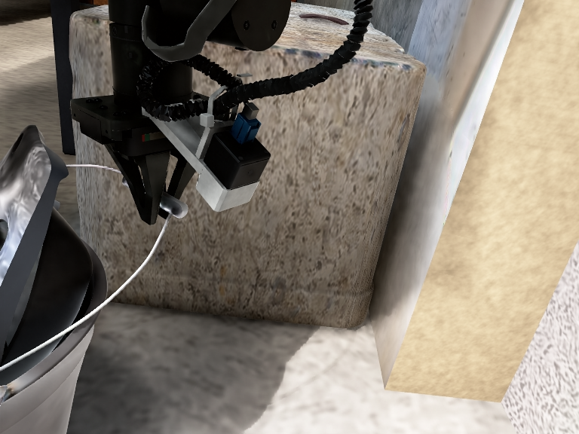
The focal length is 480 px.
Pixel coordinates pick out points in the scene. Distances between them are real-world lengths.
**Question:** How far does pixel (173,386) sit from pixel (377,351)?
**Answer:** Approx. 28.6 centimeters

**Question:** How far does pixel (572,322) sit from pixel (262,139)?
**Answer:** Approx. 40.3 centimeters

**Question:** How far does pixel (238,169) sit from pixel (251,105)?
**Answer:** Approx. 4.0 centimeters

